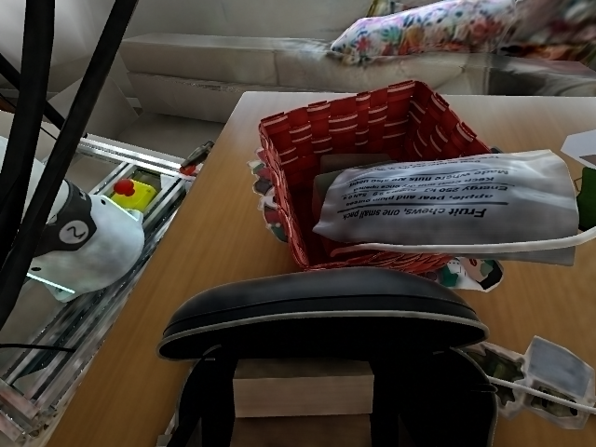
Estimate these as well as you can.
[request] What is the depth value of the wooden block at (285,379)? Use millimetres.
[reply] 127 millimetres
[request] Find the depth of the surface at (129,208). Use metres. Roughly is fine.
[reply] 0.50 metres
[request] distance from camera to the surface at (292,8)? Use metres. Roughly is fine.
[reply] 1.32 metres
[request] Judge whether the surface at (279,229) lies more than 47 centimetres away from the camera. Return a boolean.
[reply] False
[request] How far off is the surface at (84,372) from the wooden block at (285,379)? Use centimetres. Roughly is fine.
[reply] 44 centimetres
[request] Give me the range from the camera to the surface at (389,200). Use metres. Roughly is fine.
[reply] 0.13 metres
